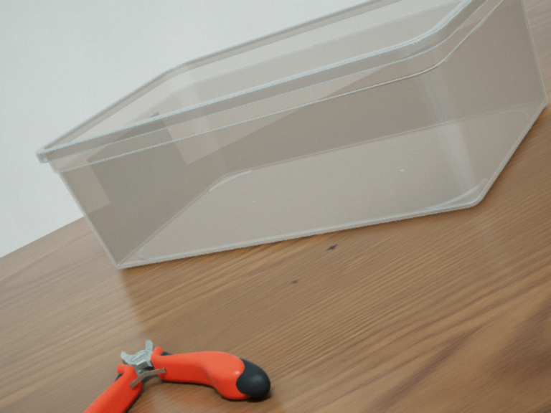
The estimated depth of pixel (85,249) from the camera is seventy-seven centimetres.
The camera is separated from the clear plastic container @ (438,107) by fifty centimetres.
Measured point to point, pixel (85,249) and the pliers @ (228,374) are thirty-eight centimetres apart.
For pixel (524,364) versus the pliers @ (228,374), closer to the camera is pixel (524,364).
